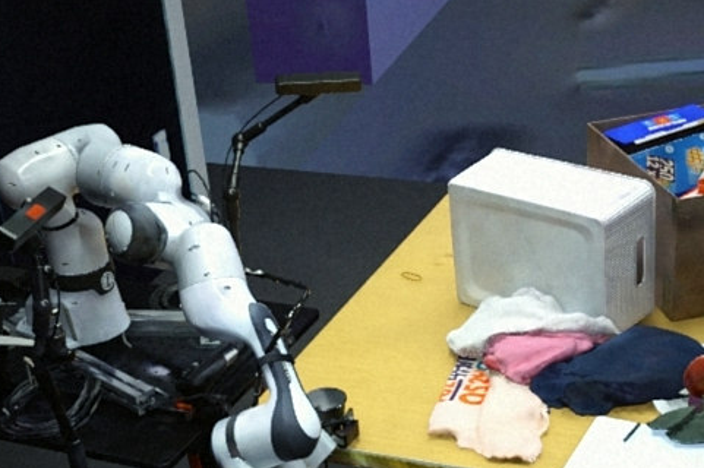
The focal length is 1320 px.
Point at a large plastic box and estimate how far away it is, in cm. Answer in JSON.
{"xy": [587, 253], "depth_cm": 245.4}
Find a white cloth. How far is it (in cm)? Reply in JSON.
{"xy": [540, 309], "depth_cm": 249.5}
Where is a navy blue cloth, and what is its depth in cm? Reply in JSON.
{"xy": [618, 361], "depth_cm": 236.2}
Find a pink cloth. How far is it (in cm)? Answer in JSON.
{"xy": [512, 351], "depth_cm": 241.3}
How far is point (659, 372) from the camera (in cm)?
231.7
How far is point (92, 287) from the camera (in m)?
2.475
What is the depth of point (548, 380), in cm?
236.0
